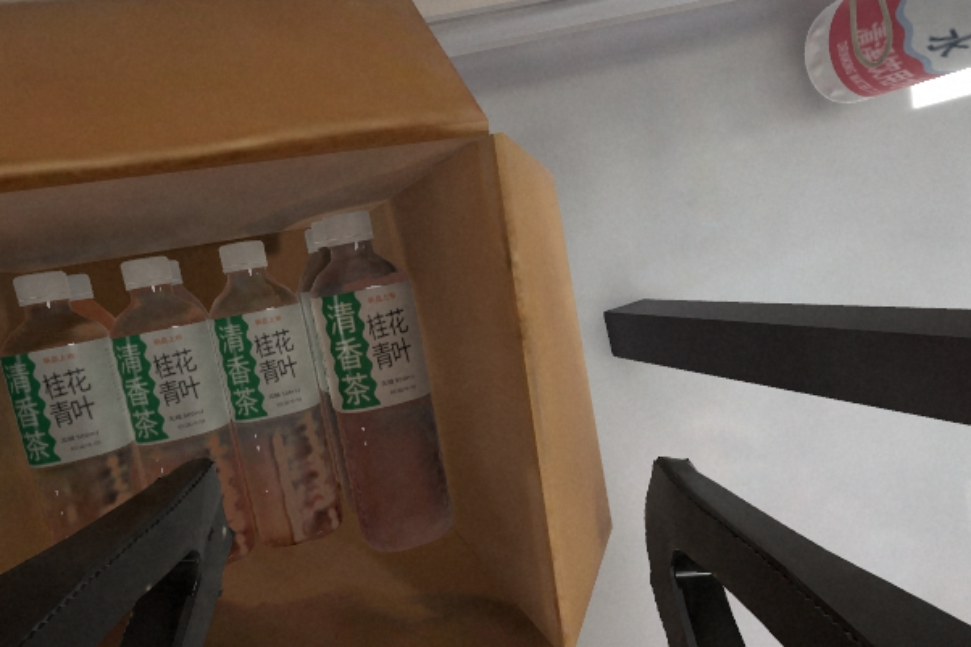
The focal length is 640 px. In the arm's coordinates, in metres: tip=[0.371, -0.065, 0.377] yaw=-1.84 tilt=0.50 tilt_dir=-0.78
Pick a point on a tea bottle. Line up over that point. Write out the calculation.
Tea bottle: at (278, 354)
Spot straight below the gripper: (298, 338)
Offset right in the image ≈ -0.013 m
Offset up in the image ≈ -0.009 m
Image right, in the arm's axes = (cos(yaw), sin(yaw)) = (cos(-1.84), sin(-1.84)) = (-0.266, -0.964)
Image up, in the arm's axes = (-sin(yaw), cos(yaw)) = (0.964, -0.266)
Move = offset right * image right + offset up * image up = -0.013 * (-0.266, -0.964) + (-0.009) * (0.964, -0.266) = (-0.005, 0.015) m
Goal = tip + move = (0.371, -0.065) + (-0.005, 0.015) = (0.366, -0.050) m
Distance to move = sqrt((-0.005)^2 + 0.015^2) = 0.016 m
Lined up already (within 0.02 m)? 0.016 < 0.02, so yes
